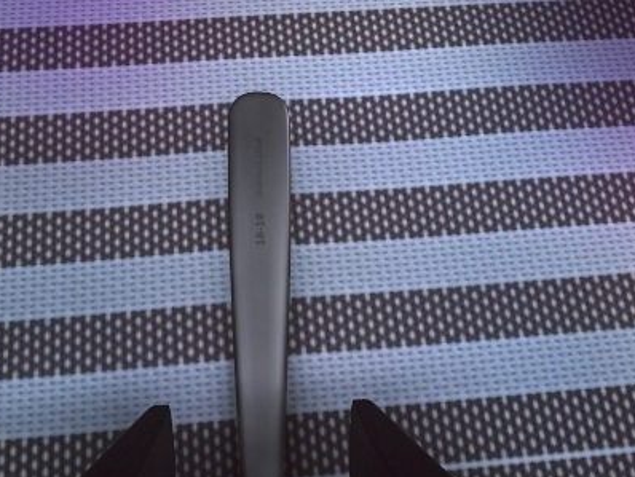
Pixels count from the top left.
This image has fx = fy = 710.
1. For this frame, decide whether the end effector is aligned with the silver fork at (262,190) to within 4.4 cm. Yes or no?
Yes
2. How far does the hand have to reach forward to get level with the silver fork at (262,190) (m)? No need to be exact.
Roughly 0.04 m ahead of the tips.
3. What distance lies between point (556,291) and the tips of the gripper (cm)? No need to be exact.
Close to 7 cm.
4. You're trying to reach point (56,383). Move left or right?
Left, as far as I can tell.
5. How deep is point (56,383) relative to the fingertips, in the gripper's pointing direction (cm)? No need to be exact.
It's 2 cm.
